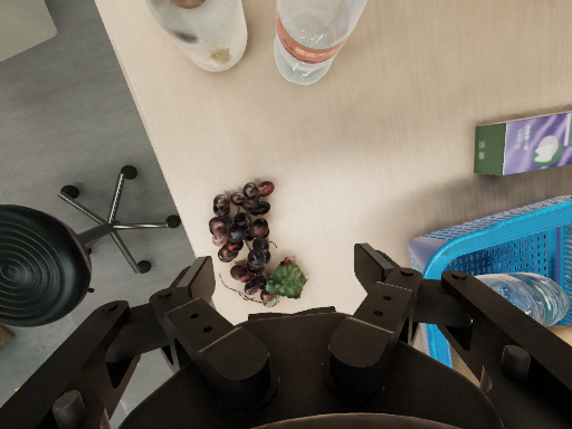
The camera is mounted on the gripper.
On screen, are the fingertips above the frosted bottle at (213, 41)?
no

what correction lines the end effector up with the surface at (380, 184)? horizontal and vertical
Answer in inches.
5.0 in right, then 1.1 in up

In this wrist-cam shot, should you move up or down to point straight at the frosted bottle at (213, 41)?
up

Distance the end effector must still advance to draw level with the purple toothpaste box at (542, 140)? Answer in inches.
4.3 in

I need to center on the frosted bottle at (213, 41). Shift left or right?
left

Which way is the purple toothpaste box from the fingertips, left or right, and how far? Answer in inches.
11.0 in right

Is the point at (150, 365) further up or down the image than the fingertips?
down

